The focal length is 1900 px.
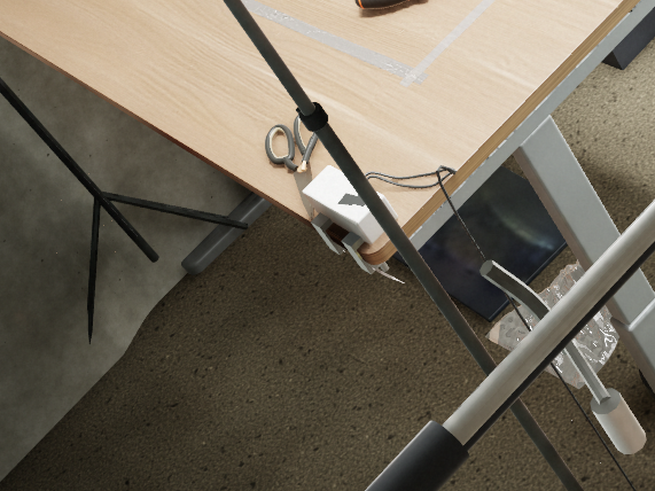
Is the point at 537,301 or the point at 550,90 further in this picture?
the point at 550,90

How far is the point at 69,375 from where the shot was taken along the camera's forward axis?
13.675ft

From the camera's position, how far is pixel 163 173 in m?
4.181

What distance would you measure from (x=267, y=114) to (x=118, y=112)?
116.4 cm

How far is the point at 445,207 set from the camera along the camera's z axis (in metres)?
2.666

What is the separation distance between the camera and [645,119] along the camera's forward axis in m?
3.920

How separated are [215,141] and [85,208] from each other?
117.8 centimetres

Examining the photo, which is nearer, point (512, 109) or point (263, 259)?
point (512, 109)

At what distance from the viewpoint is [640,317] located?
117.34 inches

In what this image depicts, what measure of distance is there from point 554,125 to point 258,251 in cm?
159.4

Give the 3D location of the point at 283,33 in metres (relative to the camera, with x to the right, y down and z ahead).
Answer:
(-0.070, -0.342, 3.075)

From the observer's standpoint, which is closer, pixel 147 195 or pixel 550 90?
pixel 550 90

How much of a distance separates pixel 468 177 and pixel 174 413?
1.517 m

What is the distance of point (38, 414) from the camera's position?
13.632 feet

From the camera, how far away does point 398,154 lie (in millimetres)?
2740

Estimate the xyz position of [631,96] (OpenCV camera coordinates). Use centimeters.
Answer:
(63.4, -31.0, 398.5)

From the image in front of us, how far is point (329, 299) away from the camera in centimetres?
402.5
